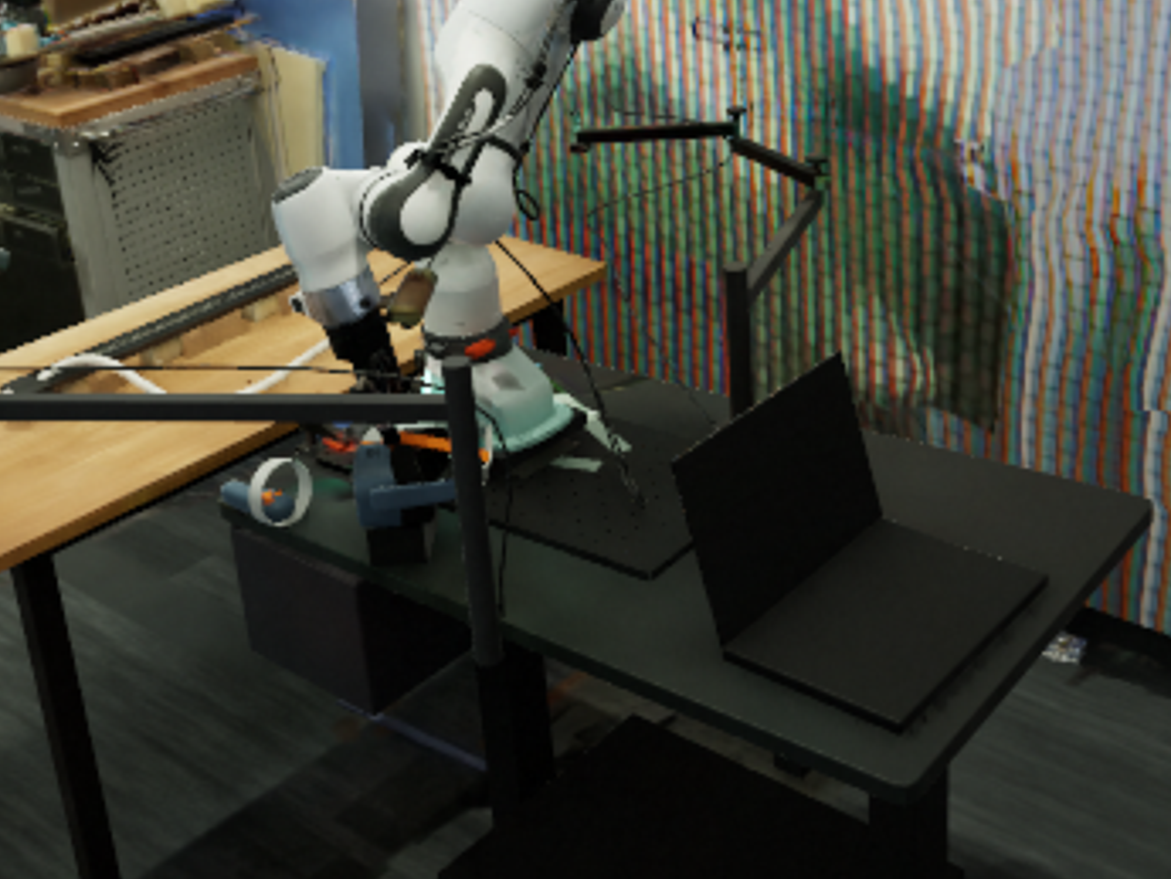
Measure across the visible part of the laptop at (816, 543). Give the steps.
Physical span ≈ 38.2 cm
Edge pixels: (713, 431), (948, 685)
Span in pixels = √((948 - 713)² + (685 - 431)²) = 346 px
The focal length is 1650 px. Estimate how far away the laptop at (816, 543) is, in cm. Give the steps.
Depth = focal length × physical span / span in pixels = 1650 × 38.2 / 346 = 182.2 cm
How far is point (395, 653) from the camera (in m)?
2.202
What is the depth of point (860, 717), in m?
1.777
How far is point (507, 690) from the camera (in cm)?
244.6
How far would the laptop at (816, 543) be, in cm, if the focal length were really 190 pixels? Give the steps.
Depth = focal length × physical span / span in pixels = 190 × 38.2 / 346 = 21.0 cm
